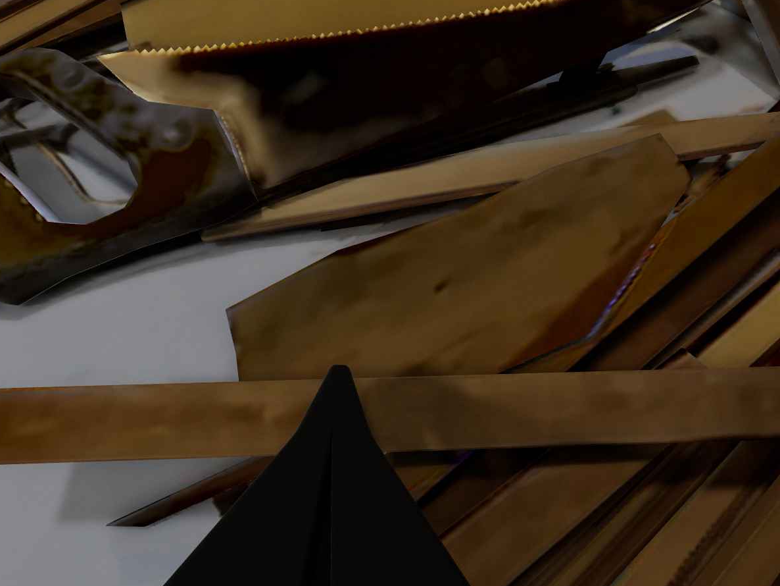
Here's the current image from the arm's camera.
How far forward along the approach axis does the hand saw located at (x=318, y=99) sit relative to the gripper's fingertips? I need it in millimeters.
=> The hand saw located at (x=318, y=99) lies ahead of the gripper tips, along the gripper axis, by 139 millimeters.
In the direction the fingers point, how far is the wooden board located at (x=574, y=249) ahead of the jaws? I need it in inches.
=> The wooden board located at (x=574, y=249) lies ahead of the gripper tips, along the gripper axis, by 2.3 inches.
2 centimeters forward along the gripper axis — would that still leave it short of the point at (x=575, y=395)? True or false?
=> false
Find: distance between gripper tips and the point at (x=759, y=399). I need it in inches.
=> The straight-line distance between the gripper tips and the point at (x=759, y=399) is 5.5 inches.
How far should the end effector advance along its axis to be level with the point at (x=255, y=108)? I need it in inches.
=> The along-axis distance from the fingertips to the point at (x=255, y=108) works out to 5.3 inches.
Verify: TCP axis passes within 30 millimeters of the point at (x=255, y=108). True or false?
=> false
